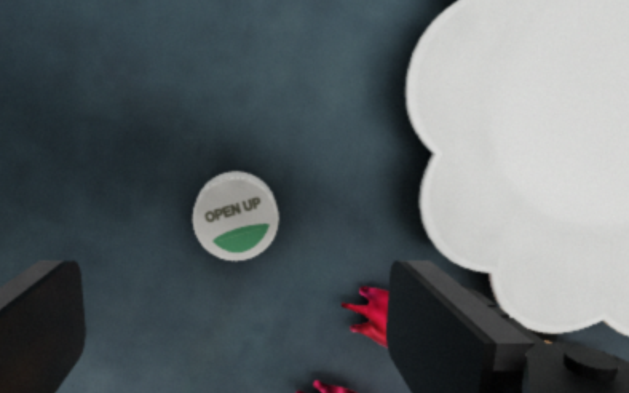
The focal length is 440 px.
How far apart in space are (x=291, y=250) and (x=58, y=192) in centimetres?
9.3

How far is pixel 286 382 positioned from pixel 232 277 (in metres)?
0.053

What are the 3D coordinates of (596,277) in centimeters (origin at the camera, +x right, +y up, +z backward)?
(10.3, -3.1, -18.3)

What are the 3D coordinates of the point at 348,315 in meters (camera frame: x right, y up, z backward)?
(0.012, -0.049, -0.184)

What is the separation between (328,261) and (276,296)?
0.025 meters

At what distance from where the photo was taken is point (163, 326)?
17.1cm

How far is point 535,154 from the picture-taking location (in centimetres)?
18.0

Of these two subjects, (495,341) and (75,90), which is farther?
(75,90)

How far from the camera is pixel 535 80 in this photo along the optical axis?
17.4 cm

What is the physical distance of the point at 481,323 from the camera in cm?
6.7

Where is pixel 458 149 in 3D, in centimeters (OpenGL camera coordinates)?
(4.8, 1.6, -16.4)

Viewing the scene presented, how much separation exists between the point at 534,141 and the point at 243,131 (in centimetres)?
10.8

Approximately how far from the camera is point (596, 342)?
0.205 metres

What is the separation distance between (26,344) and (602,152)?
19.8 cm

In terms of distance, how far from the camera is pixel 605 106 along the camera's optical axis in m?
0.181

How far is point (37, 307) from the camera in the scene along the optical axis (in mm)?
68

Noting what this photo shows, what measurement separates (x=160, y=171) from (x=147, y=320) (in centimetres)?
6.2

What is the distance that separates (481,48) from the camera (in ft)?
0.535

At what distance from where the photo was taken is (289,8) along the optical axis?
15.7cm

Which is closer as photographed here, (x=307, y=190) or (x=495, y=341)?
(x=495, y=341)
